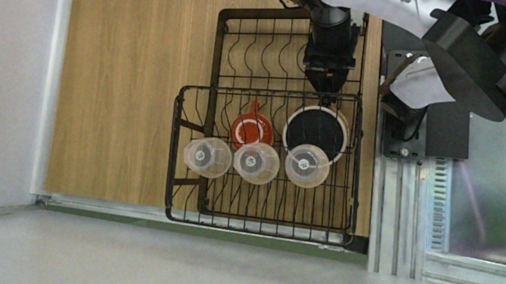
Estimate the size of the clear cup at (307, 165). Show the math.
Real size ≈ 6.2 cm
Edge pixels: (307, 144), (307, 187)
Apparent size = 187 - 144 = 43 px
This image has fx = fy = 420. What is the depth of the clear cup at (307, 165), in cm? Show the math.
Distance from the camera = focal length × real size / apparent size = 420 × 6.2 / 43 = 60.6 cm
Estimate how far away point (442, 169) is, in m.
0.76
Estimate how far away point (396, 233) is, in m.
0.78
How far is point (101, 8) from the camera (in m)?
1.00
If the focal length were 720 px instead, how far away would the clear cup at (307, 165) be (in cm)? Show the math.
Distance from the camera = focal length × real size / apparent size = 720 × 6.2 / 43 = 103.8 cm
